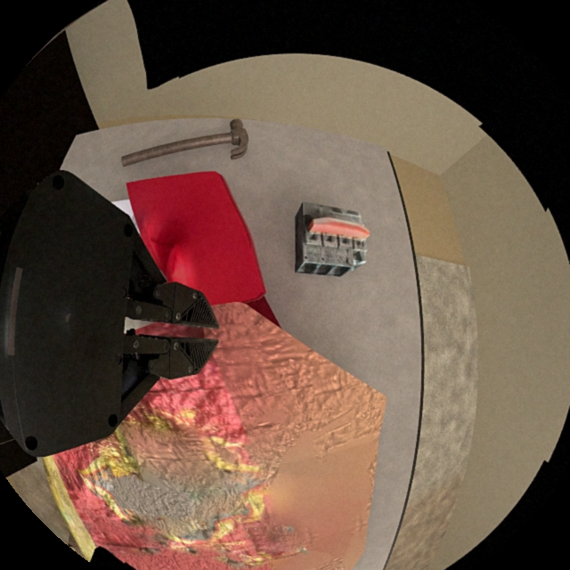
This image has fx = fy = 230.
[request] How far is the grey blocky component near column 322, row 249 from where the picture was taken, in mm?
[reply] Approx. 326 mm.
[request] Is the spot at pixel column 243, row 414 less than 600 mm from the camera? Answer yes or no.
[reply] Yes.
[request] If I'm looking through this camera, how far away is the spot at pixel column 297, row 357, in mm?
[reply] Approx. 241 mm.
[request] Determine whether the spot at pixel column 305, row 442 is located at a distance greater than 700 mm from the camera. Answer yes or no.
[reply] No.
